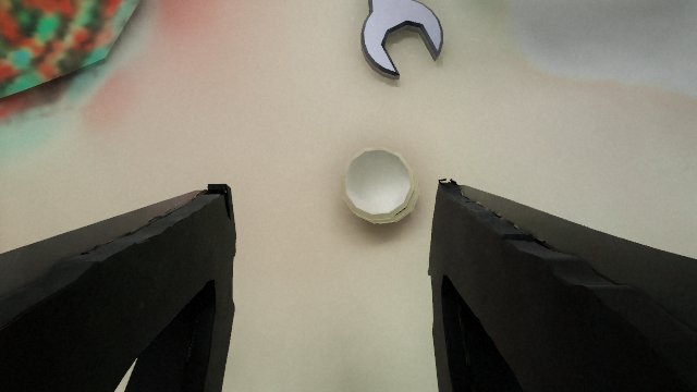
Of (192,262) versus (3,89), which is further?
(3,89)

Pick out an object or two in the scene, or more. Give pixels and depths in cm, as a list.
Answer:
- wrench [396, 20]: 12.9 cm
- off-white button [373, 171]: 11.5 cm

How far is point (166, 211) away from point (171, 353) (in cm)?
1.8

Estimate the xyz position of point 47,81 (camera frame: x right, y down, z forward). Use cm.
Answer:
(-7.5, -2.9, 13.1)

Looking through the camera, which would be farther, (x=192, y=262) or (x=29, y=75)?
(x=29, y=75)

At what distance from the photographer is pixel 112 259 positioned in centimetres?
3.7

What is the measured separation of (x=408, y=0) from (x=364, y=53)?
1.7 cm

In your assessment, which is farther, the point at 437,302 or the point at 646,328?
the point at 437,302

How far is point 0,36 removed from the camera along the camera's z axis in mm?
117

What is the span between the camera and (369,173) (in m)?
0.12

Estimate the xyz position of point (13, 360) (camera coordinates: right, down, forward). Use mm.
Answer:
(-17, 8, 27)

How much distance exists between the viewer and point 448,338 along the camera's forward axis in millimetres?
64

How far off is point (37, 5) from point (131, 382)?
0.09 metres

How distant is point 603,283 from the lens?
0.03m

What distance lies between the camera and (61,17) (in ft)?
0.39

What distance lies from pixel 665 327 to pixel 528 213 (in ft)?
0.09

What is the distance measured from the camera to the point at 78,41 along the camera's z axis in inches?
5.01

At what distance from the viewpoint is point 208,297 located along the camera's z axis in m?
0.07
